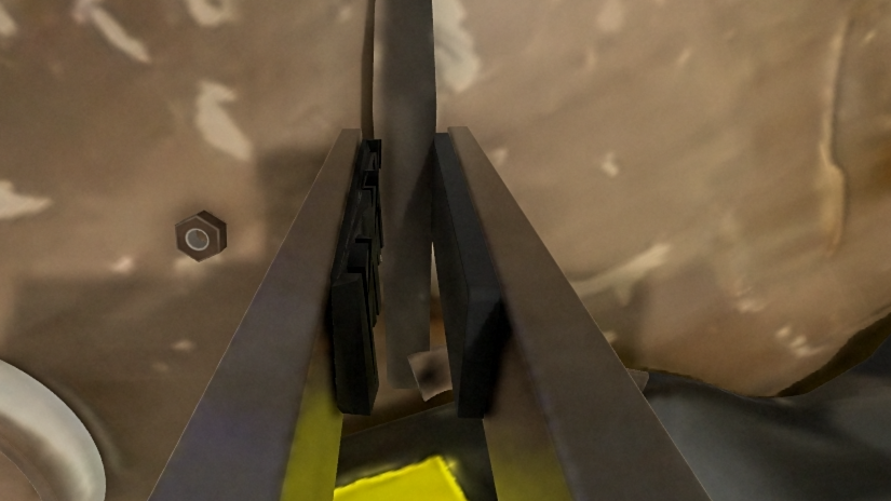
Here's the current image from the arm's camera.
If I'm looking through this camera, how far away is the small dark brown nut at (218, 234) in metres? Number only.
0.11
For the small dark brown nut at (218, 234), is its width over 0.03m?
no
